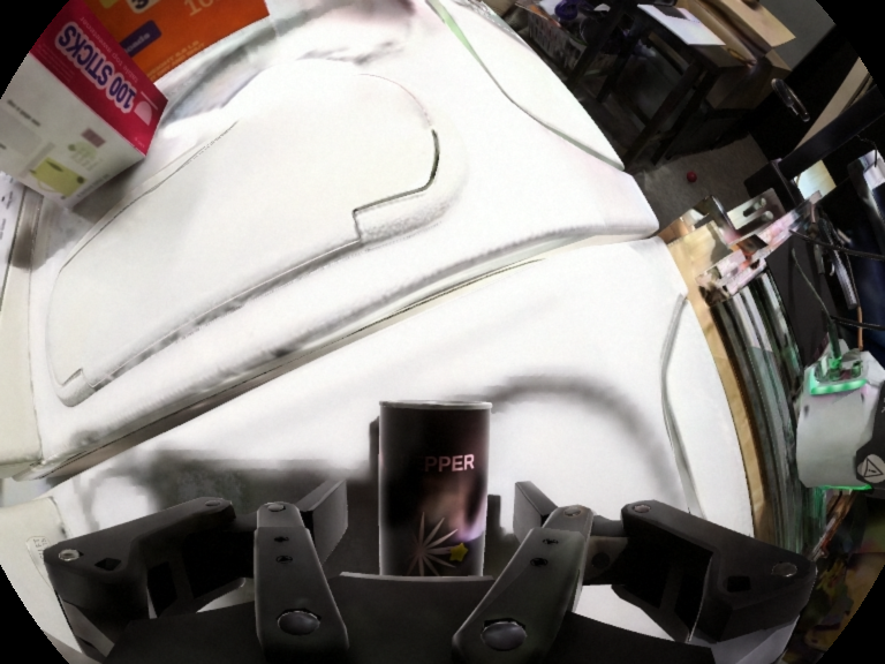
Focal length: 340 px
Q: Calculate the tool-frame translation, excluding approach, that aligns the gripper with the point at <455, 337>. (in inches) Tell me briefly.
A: Shift 0.4 in to the right and 2.7 in up.
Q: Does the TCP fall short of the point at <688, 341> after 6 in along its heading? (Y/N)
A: N
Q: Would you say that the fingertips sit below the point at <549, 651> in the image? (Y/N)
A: N.
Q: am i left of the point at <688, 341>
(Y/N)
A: Y
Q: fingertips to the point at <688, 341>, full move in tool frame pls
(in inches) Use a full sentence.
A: The gripper should go 7.2 in to the right, 2.8 in up and 2.7 in forward.
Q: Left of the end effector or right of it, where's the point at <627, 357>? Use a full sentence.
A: The lateral correction needed for the point at <627, 357> is to the right.
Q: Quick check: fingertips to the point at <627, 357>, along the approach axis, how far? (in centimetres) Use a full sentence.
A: Projected onto the approach axis, the distance from the fingertips to the point at <627, 357> comes to 1.8 cm.
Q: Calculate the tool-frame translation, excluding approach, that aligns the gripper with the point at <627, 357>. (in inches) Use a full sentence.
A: It's 3.8 in to the right and 2.3 in up in the gripper's frame.
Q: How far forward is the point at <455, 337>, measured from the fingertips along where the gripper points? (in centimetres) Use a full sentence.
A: The approach-axis offset between the TCP and the point at <455, 337> is 1.6 cm.
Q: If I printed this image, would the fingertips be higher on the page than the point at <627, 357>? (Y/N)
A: N.
